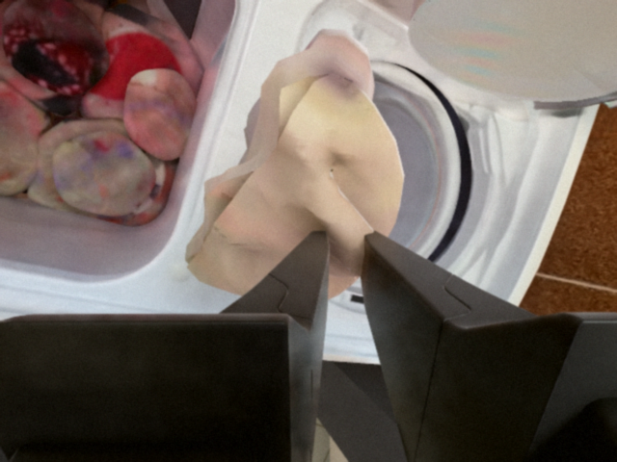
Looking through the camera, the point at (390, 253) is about 0.084 m away.
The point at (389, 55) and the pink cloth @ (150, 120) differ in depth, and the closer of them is the point at (389, 55).
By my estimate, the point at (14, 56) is 0.451 m from the camera.
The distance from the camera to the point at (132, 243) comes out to 0.400 m.
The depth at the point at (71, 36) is 0.470 m.
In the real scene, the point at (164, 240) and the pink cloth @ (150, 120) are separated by 0.225 m, point to point.
